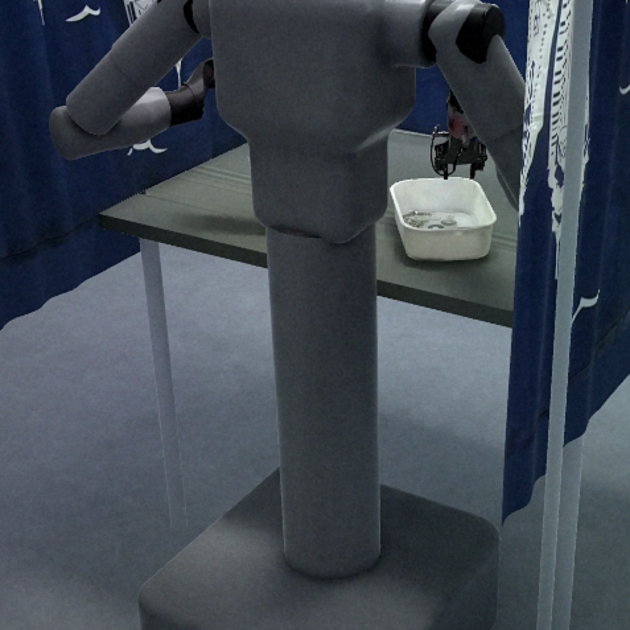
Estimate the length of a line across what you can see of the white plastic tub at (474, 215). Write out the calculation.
Real size ≈ 17.7 cm
Edge pixels: (396, 222), (496, 215)
Size in pixels = sqrt((496 - 396)^2 + (222 - 215)^2) = 100 px
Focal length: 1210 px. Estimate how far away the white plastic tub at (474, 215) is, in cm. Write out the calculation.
Distance from the camera = focal length * real size / size in pixels = 1210 * 17.7 / 100 = 214.2 cm
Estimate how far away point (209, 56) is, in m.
2.457
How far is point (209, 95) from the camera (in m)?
2.483
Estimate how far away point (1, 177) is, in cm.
206.3
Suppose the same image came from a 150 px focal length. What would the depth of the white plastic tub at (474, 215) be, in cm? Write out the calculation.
Distance from the camera = focal length * real size / size in pixels = 150 * 17.7 / 100 = 26.6 cm
